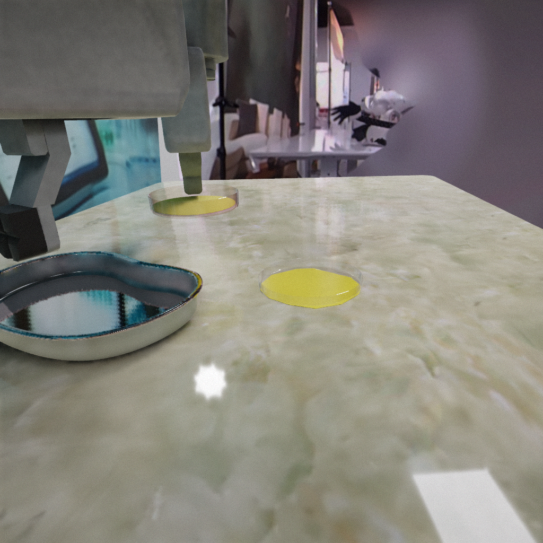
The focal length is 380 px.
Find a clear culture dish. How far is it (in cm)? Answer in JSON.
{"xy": [167, 206], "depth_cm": 32.2}
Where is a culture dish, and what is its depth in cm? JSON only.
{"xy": [322, 274], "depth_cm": 33.8}
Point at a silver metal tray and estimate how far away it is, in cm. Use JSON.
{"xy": [84, 300], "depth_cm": 30.6}
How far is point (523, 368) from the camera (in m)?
0.207
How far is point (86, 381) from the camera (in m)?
0.211
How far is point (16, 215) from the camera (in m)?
0.127
